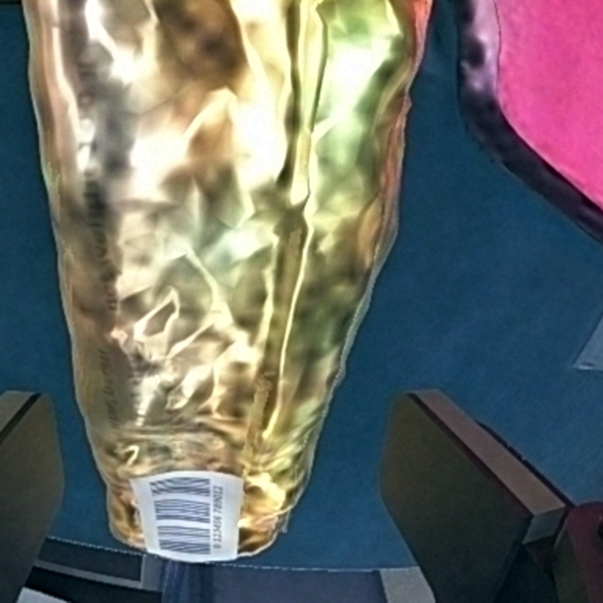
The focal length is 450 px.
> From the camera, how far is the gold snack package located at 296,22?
It's 0.044 m away.
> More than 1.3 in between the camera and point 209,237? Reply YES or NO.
YES
